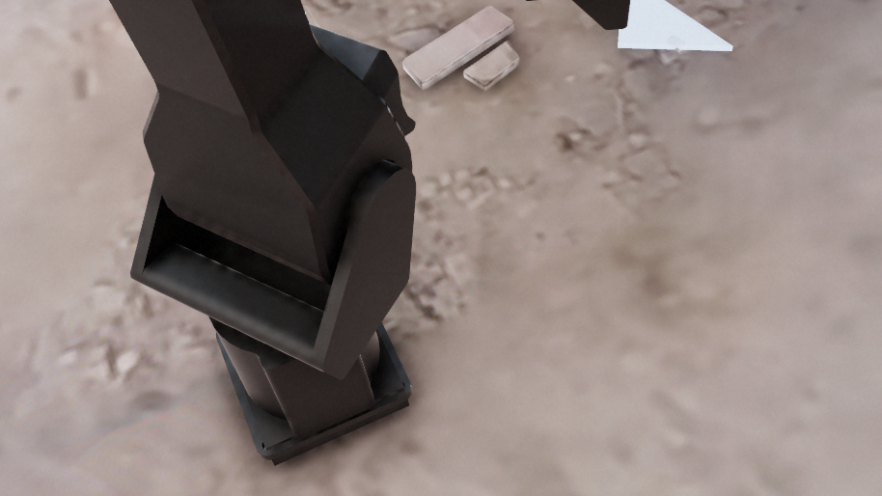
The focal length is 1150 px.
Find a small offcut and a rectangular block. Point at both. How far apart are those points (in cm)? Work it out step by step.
Small offcut: pixel (509, 57), depth ≈ 57.4 cm
Rectangular block: pixel (457, 42), depth ≈ 58.2 cm
Difference in the image plane ≈ 2.7 cm
Depth difference = 58.2 - 57.4 = 0.8 cm
Straight-line distance = √(difference in the image plane² + depth difference²) = √(2.7² + 0.8²) = 2.8 cm
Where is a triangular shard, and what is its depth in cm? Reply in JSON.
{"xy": [664, 24], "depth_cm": 58.0}
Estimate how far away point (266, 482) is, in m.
0.457
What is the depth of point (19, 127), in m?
0.584
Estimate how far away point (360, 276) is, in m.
0.381
